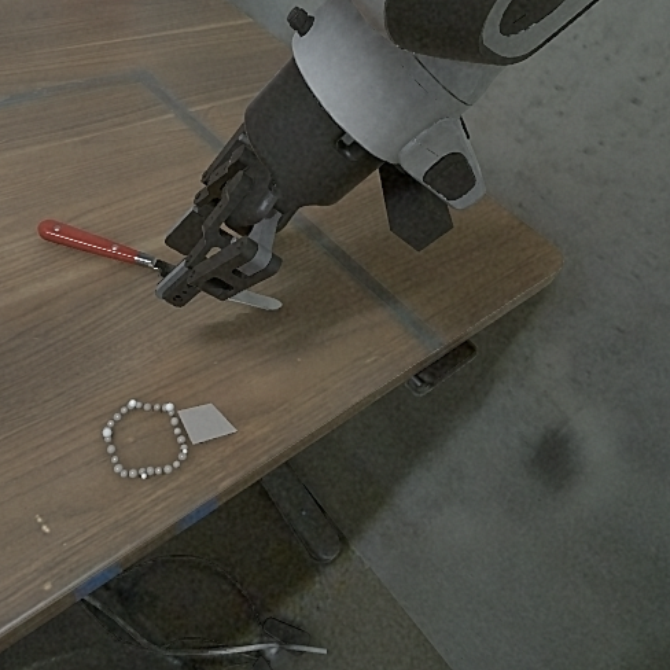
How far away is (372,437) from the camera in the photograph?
1.045 m

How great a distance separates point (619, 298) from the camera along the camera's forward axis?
1.996ft

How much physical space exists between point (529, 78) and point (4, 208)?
50.4cm

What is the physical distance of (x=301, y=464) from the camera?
1300 mm

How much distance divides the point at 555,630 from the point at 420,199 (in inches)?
31.84

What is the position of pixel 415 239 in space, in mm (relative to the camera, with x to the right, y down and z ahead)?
(45, -54, 336)

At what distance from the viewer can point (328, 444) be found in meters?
1.172

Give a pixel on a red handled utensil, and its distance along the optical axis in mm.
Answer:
(88, 243), 475 mm

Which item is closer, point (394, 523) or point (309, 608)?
point (394, 523)

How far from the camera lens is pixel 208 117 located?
0.648m

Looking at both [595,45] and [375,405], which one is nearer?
[595,45]

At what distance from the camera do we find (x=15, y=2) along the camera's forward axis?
720mm

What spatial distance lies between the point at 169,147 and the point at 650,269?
1.597 ft

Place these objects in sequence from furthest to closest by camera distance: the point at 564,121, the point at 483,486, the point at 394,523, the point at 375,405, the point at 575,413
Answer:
1. the point at 394,523
2. the point at 375,405
3. the point at 483,486
4. the point at 575,413
5. the point at 564,121

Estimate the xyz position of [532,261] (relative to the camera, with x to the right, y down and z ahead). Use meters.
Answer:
(0.198, -0.075, 0.609)

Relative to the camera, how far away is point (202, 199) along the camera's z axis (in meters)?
0.385

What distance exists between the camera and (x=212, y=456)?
39.8 cm

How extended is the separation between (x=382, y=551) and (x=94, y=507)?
0.917m
